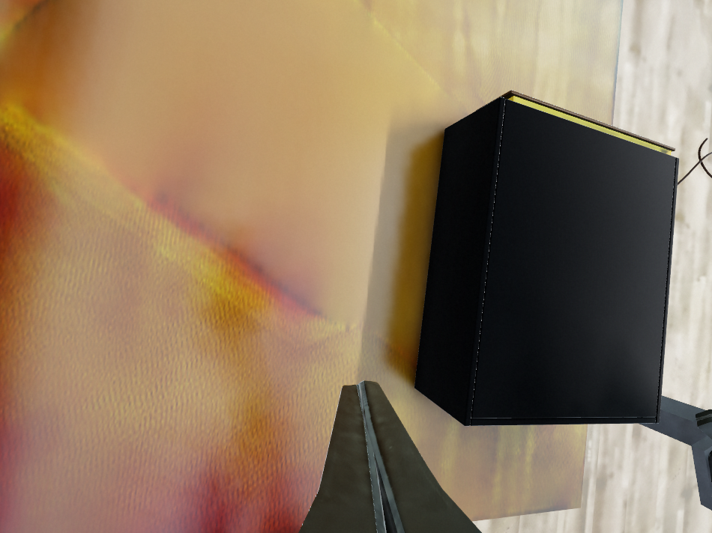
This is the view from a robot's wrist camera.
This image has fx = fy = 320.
Q1. If the end effector should aim straight at the spot at pixel x=69, y=105, what in-plane move is needed?
A1. left: 186 millimeters, up: 70 millimeters

Q2. Tell me the end-effector-frame translation to the spot at pixel x=124, y=451.
A2. left: 152 millimeters, down: 154 millimeters, forward: 88 millimeters

Q3. Left of the end effector or right of it, where's the black box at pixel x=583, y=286?
A3. right

Q4. left or right of the jaws: the spot at pixel x=500, y=172
A4. right

Q5. How far forward along the approach axis does the black box sit relative to the gripper's fingertips?
A5. 167 millimeters

